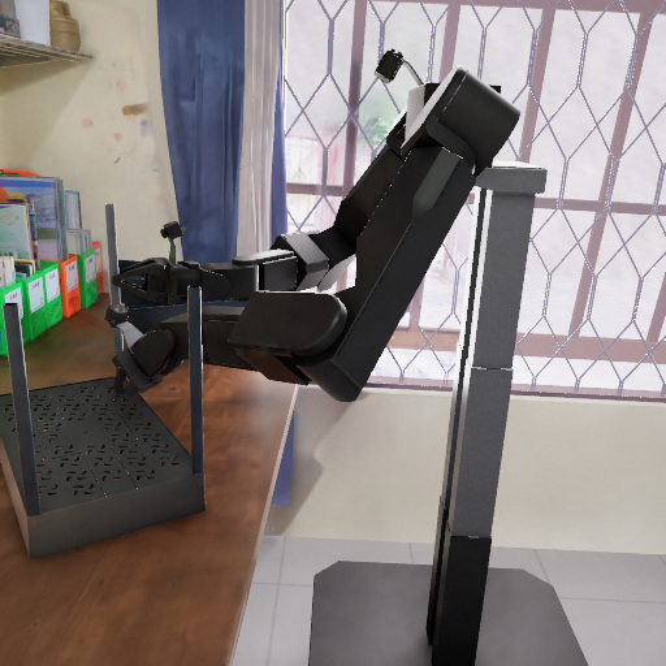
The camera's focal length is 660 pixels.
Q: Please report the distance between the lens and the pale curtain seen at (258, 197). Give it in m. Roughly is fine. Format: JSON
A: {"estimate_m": 1.8}
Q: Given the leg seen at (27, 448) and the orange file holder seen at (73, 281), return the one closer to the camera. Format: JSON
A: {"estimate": "leg"}
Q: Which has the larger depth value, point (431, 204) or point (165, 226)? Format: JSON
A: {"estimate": "point (165, 226)"}
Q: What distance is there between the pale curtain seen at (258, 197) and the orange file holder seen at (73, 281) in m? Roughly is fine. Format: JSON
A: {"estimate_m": 0.5}
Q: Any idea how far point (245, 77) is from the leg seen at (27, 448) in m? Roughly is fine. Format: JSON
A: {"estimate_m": 1.2}
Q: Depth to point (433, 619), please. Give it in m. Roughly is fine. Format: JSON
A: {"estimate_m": 1.4}
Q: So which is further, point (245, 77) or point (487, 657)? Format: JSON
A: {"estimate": "point (245, 77)"}
